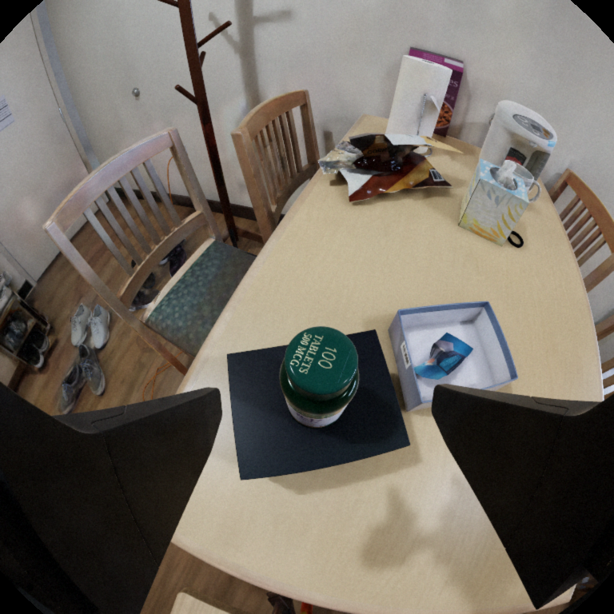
Which is farther out, the shoe rack at (27, 321) or the chair at (193, 296)?
=> The shoe rack.
Which is farther out, the spot at (453, 220) or the spot at (125, 274)?
=> The spot at (125, 274).
Which is farther out, the spot at (311, 520) or the spot at (164, 364)?
=> The spot at (164, 364).
Which is farther out, the spot at (182, 525) or the spot at (254, 40)?
=> The spot at (254, 40).
Need depth of the spot at (381, 412) from the camera. (Unit: millimetres)
=> About 230 millimeters.
Any idea how far the shoe rack at (27, 321) is from the chair at (193, 296)? (Unit: millimetres)
=> About 1399 millimeters.
Roughly how far is the spot at (311, 520) from the spot at (182, 525) in the actual scene? (Unit: millimetres)
=> About 162 millimeters.
Estimate the true distance between the spot at (164, 364) and the spot at (254, 40). (Unit: millimetres)
=> About 1476 millimeters.
